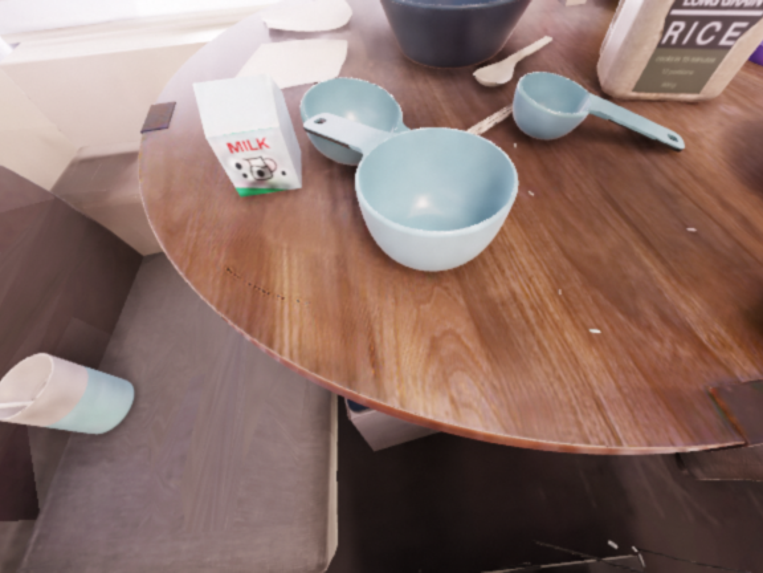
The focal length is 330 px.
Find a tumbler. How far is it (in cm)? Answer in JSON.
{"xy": [74, 386], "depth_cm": 72.5}
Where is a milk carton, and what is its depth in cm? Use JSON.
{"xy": [232, 121], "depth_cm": 22.1}
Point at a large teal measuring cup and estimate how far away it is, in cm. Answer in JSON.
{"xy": [461, 179], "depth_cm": 22.8}
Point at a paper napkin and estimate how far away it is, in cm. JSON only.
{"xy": [330, 17], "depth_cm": 44.4}
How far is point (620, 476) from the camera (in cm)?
104.3
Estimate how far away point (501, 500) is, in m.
1.026
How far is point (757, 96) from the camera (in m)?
0.306
